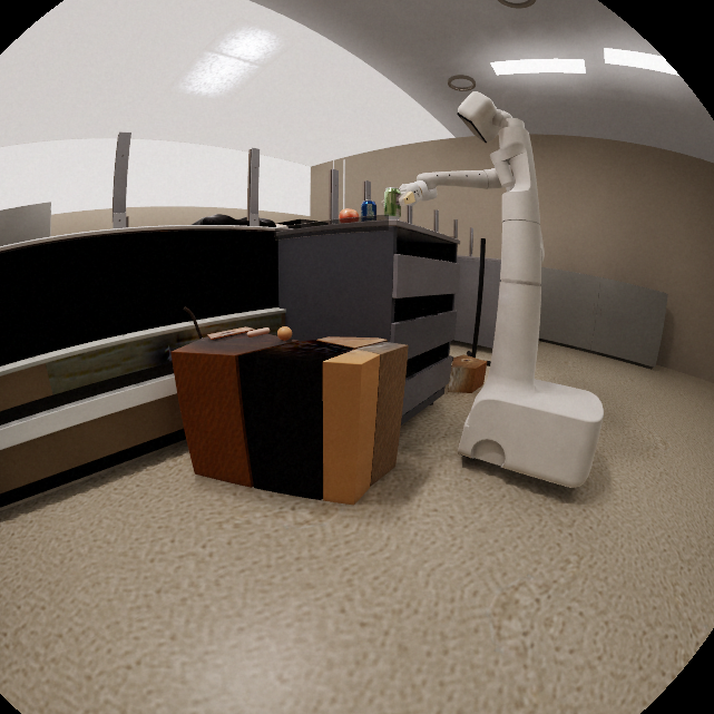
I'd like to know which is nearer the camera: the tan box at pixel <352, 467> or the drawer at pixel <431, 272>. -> The tan box.
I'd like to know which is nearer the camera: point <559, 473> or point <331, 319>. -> Point <559, 473>.
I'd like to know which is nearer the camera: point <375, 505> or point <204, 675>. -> Point <204, 675>.
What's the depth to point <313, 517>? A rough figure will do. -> 84 cm.
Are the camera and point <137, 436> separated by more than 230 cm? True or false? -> False.
